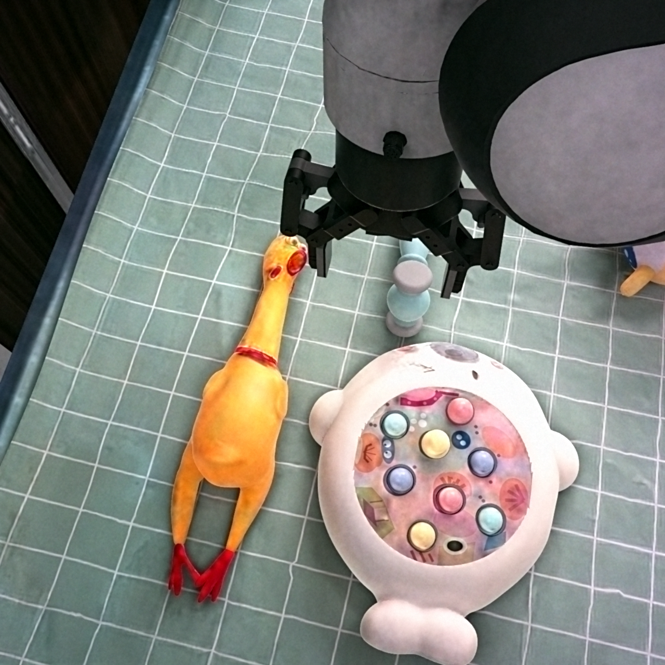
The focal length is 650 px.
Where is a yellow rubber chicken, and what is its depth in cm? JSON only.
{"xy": [223, 433], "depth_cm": 51.1}
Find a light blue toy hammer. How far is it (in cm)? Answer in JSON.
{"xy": [402, 314], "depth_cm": 57.4}
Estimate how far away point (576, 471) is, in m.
0.547
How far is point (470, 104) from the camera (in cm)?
19.2
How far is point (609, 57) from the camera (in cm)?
16.1
